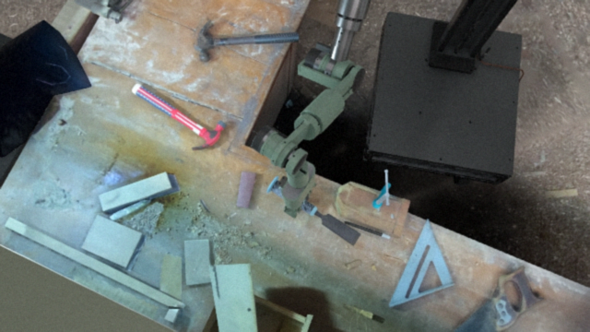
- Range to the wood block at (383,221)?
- 1.50 metres.
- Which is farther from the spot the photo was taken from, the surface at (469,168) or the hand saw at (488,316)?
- The surface at (469,168).
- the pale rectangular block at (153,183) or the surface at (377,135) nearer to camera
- The pale rectangular block at (153,183).
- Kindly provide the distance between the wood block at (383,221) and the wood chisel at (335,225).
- 0.14 metres.
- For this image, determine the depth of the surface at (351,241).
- 1.44 metres.
